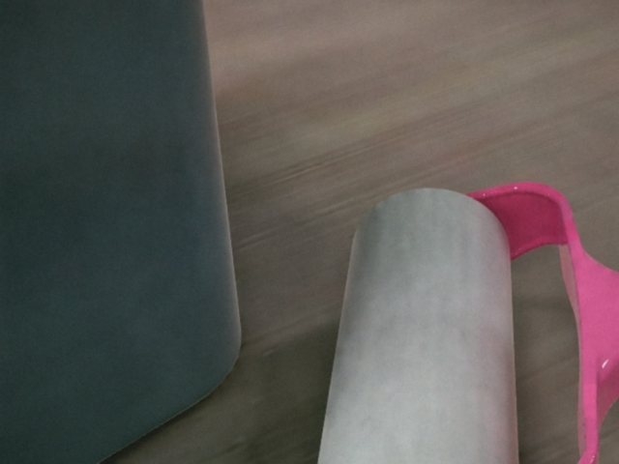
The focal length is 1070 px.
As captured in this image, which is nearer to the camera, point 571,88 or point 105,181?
point 105,181

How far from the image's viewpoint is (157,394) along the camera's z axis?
272 mm

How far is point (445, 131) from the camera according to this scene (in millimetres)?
390

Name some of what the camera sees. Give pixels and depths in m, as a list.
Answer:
- white lint roller refill (444,268): 0.254 m

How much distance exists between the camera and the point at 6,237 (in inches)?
8.77

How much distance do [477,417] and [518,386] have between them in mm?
64

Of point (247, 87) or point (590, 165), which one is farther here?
point (247, 87)

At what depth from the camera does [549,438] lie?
0.262 meters

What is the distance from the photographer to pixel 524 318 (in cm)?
30.0

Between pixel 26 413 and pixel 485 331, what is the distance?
0.107 meters

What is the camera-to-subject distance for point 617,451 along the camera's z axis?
0.256 meters

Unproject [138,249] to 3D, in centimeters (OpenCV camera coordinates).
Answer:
(-3.9, 0.4, 24.7)

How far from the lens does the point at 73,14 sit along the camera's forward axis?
210 millimetres

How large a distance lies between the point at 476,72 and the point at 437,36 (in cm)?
3.9

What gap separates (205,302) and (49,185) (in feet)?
0.200

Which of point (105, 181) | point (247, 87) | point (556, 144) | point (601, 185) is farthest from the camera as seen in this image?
point (247, 87)

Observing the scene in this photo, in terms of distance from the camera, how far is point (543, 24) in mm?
453

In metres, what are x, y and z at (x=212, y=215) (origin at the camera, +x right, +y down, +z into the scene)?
(-0.024, -0.004, 0.263)
